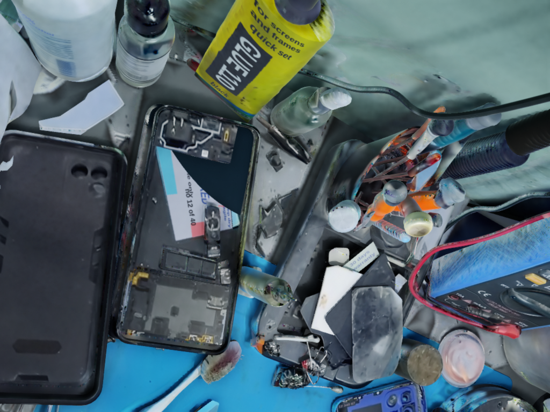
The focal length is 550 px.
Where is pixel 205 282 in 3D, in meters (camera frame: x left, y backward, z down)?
(0.049, -0.388, 0.054)

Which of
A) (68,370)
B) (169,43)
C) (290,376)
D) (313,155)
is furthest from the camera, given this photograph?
(313,155)

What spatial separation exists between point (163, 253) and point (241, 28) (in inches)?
6.41

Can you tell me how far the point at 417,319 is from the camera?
1.516ft

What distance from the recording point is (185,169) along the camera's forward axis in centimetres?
38.6

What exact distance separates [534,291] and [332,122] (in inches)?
7.68

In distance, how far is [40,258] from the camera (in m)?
0.37

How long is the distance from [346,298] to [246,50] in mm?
194

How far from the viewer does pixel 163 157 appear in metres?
0.38

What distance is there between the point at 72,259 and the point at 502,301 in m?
0.31

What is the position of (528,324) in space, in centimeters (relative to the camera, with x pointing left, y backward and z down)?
(-20.3, -43.6, 9.5)

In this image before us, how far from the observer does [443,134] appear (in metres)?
0.30

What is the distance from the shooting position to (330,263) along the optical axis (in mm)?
407

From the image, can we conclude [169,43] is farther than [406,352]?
No

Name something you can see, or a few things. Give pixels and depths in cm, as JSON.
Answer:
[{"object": "small bottle", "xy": [296, 109], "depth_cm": 36.8}, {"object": "clear bottle", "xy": [134, 64], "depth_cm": 34.2}, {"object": "pink lid", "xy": [467, 348], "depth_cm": 45.9}, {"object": "disassembled black phone", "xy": [165, 203], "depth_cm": 38.1}, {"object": "dark phone", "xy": [213, 177], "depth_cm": 39.2}]

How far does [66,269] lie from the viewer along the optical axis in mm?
371

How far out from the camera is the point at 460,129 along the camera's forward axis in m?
0.32

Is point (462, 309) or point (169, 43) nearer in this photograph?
point (169, 43)
